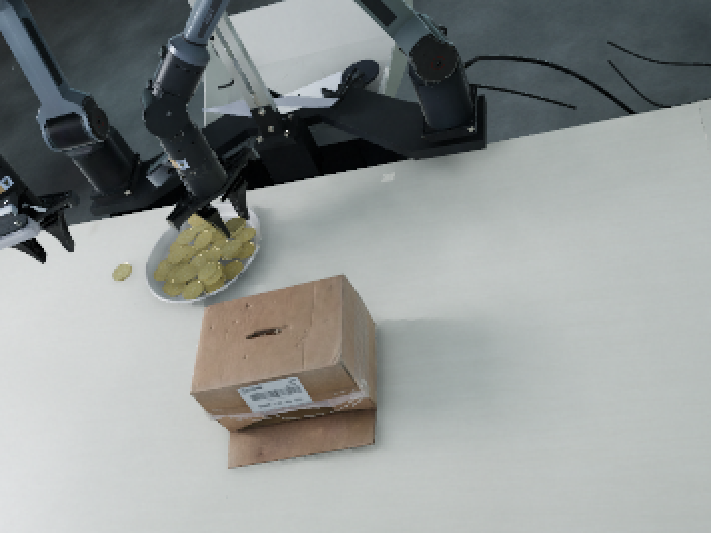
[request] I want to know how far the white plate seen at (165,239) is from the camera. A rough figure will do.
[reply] 137 cm from the camera.
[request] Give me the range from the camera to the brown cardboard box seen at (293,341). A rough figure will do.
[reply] Maybe 101 cm.
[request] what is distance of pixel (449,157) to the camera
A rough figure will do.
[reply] 129 cm.
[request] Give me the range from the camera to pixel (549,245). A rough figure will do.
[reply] About 111 cm.
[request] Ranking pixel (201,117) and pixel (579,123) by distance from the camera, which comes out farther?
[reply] Pixel (201,117) is the farther one.
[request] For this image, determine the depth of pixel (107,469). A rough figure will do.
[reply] Roughly 112 cm from the viewpoint.
